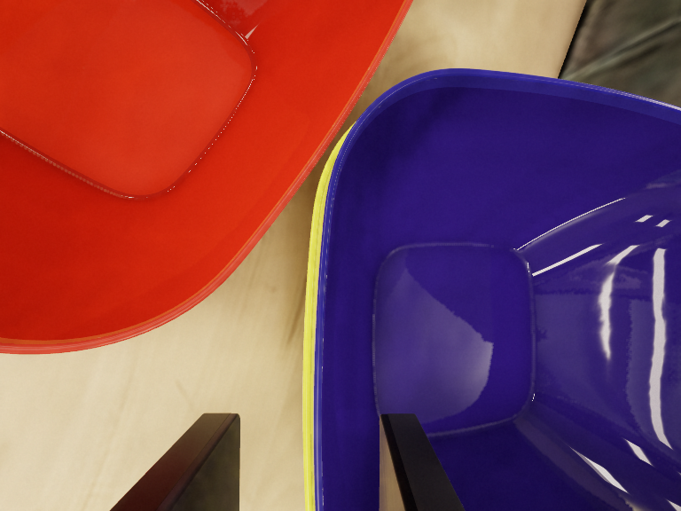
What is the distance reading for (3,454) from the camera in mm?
126

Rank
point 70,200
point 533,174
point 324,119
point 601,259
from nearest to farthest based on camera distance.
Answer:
point 324,119
point 70,200
point 533,174
point 601,259

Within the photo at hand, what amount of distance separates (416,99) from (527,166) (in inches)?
3.04

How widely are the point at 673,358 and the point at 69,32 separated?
32.0 centimetres

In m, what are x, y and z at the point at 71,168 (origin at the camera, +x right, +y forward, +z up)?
(-0.116, 0.137, 0.038)

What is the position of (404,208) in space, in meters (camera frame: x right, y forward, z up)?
(0.030, 0.148, 0.022)

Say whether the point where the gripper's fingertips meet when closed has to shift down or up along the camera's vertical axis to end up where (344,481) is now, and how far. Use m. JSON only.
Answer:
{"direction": "down", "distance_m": 0.041}

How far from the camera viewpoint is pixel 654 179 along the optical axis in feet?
0.488

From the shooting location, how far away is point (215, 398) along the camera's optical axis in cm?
15.1

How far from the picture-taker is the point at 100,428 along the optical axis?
0.448 ft

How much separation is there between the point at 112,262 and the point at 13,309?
0.033m

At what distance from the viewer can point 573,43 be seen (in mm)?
242

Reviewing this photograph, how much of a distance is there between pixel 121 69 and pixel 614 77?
0.272 m

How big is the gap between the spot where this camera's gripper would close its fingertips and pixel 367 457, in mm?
98

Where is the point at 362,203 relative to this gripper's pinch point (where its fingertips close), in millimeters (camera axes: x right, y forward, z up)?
(14, 62, 61)

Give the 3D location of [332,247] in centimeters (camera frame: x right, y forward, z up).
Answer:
(-0.2, 9.6, 0.3)

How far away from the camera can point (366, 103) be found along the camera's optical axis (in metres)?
0.189

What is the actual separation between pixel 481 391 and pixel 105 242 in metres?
0.196

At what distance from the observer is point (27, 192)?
118mm

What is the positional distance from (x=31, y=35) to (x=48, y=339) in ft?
0.487

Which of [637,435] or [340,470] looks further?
[637,435]

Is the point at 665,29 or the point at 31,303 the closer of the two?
the point at 31,303

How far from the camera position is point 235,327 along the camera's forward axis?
15.6 cm

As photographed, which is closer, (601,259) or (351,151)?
(351,151)

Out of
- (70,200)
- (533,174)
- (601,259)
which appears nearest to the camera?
(70,200)

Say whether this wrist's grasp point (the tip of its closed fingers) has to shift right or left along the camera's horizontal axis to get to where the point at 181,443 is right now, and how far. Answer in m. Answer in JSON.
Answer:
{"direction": "left", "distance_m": 0.019}

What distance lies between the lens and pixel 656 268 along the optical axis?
160mm
